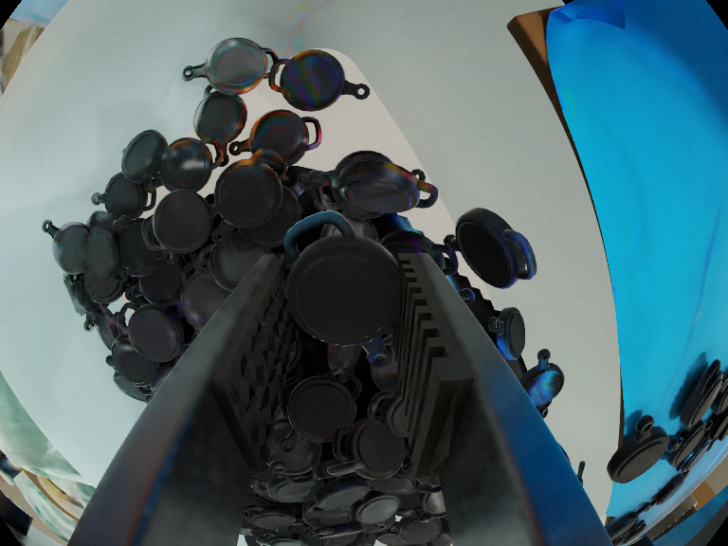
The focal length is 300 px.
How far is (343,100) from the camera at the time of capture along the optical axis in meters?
0.117

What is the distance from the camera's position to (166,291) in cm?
11.1

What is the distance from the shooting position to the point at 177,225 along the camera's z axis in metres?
0.103

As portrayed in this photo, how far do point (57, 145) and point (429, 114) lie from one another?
0.517 feet

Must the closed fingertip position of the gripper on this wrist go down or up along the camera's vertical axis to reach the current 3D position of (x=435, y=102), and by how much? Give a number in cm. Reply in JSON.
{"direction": "up", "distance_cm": 7.1}

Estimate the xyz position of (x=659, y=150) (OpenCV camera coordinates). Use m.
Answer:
(0.061, -0.025, 0.037)

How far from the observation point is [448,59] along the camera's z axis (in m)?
0.076

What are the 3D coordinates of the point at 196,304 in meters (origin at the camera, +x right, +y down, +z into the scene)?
(-0.066, 0.012, 0.105)

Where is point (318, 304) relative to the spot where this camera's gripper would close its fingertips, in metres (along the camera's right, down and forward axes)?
(-0.005, 0.000, -0.008)

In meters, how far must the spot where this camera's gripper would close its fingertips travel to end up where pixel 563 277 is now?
0.078

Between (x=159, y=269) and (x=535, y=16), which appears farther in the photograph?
(x=159, y=269)

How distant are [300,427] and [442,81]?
133mm

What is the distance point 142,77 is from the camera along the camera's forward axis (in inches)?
3.03

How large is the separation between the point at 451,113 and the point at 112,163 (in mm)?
157

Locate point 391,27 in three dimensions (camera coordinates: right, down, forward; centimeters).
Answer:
(1.0, -9.2, 8.6)

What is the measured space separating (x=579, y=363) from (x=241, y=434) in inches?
5.27

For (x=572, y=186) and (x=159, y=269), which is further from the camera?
(x=159, y=269)

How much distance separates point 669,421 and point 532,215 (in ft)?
0.337

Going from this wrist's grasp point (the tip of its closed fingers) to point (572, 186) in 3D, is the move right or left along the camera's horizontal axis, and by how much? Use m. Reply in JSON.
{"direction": "right", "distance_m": 0.060}

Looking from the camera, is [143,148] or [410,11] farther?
[143,148]

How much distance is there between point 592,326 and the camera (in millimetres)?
86

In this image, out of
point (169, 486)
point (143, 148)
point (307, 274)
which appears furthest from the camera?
point (143, 148)

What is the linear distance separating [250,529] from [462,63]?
0.749 feet

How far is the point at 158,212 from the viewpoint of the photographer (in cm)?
9.9

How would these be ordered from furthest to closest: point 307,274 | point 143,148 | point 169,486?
point 143,148 > point 307,274 > point 169,486

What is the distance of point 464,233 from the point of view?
0.088 meters

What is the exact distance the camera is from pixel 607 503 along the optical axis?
0.095m
